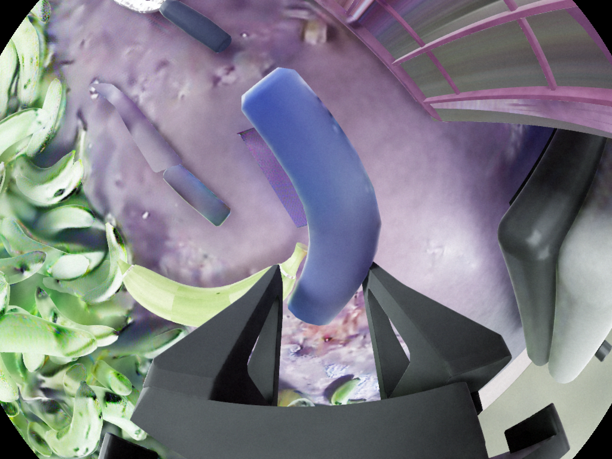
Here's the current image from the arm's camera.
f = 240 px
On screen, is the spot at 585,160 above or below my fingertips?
Above
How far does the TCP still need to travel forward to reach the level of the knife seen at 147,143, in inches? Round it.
4 inches
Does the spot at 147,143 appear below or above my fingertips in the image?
Above
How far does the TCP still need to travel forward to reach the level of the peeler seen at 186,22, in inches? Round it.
4 inches
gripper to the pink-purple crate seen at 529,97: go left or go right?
Right
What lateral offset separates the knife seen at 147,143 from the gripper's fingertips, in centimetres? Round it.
14 centimetres left
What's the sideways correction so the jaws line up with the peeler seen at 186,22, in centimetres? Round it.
11 centimetres left
